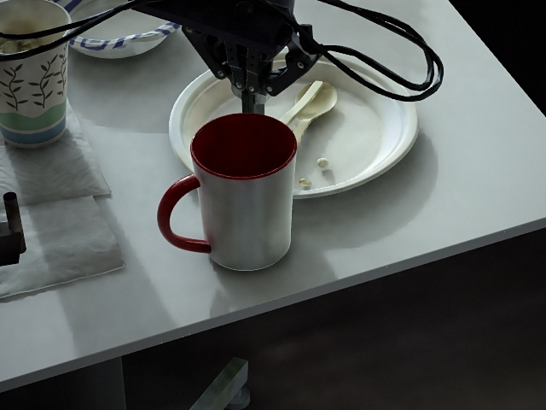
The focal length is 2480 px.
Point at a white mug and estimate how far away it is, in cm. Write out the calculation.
Pixel: (256, 187)
Edge pixels: (221, 265), (231, 113)
Apparent size = √((231 - 221)² + (265 - 113)²) = 152 px
Actual size ≈ 12.9 cm
Distance from the camera = focal length · actual size / apparent size = 2480 · 12.9 / 152 = 210.5 cm
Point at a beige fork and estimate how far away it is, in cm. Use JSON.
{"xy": [309, 97], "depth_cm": 225.8}
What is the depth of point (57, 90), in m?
2.196
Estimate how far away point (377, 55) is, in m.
2.333
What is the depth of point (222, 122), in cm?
208.8
